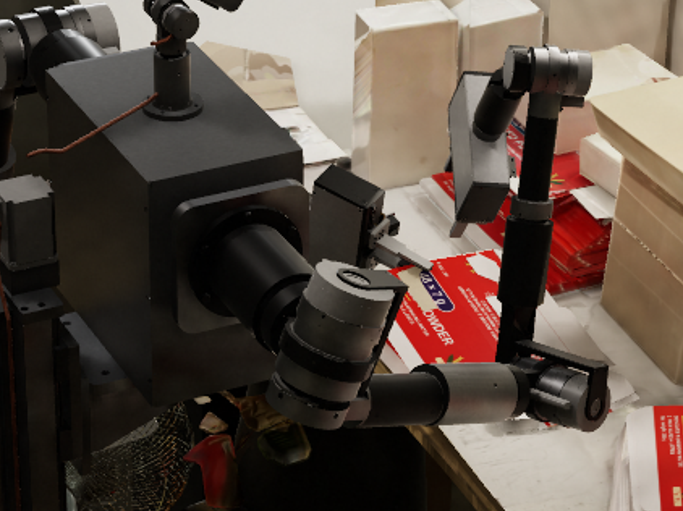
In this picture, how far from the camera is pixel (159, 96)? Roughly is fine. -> 3.0 metres.
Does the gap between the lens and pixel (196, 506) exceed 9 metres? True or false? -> False.
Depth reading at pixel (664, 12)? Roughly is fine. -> 4.0 metres.
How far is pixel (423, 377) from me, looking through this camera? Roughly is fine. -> 2.9 metres.
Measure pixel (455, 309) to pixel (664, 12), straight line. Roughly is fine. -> 0.7 metres.
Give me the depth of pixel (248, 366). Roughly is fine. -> 3.1 metres.
